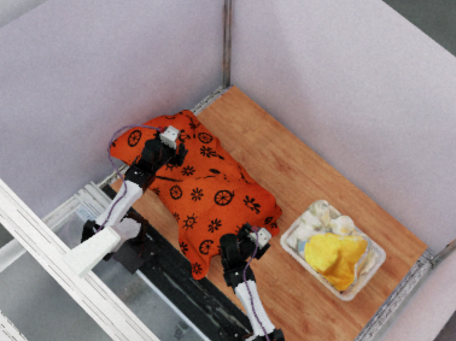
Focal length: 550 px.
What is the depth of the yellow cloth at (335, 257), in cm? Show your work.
Physical span ≈ 19.6 cm
Opposite edges: (305, 246), (354, 265)
Span in the image = √((354 - 305)² + (265 - 246)²) = 53 px
Depth = focal length · physical span / span in the image = 550 · 19.6 / 53 = 203.4 cm
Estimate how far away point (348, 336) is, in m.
2.046
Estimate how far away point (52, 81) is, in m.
1.634
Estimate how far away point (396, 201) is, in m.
2.223
